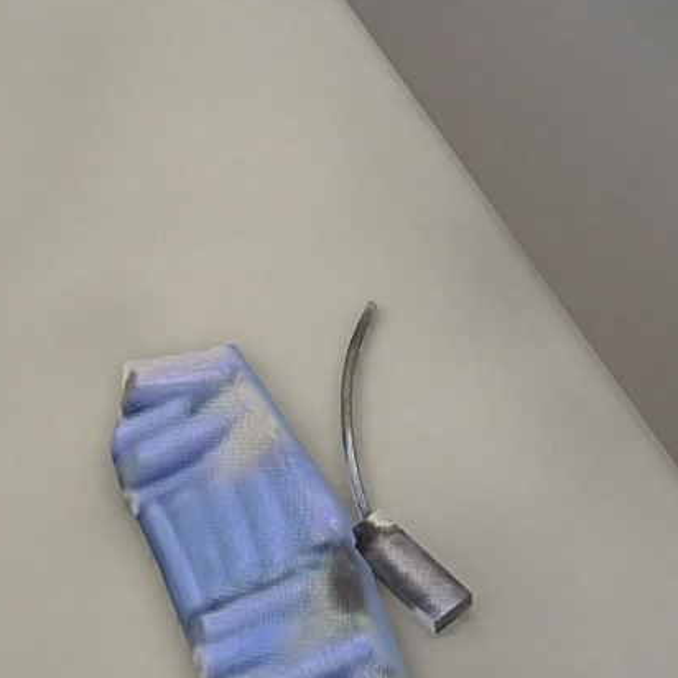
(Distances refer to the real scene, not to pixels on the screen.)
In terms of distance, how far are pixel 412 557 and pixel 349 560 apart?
0.028 meters

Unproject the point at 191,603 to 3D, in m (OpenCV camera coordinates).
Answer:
(-0.066, 0.118, 0.725)

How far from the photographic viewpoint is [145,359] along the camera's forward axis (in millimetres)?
828

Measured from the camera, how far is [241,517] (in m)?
0.749

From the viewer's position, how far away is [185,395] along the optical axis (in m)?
0.800

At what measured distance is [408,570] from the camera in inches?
28.67

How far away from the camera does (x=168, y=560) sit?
74.4cm

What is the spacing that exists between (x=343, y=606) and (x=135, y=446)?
137 millimetres

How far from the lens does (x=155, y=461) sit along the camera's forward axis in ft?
2.539

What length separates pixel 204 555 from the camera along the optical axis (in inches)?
29.04

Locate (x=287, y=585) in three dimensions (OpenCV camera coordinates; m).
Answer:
(-0.023, 0.109, 0.722)

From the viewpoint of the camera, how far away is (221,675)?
0.699 meters

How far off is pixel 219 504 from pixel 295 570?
5.2 centimetres

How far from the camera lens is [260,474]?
30.06 inches

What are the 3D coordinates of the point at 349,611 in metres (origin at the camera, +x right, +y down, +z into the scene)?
(0.004, 0.118, 0.711)
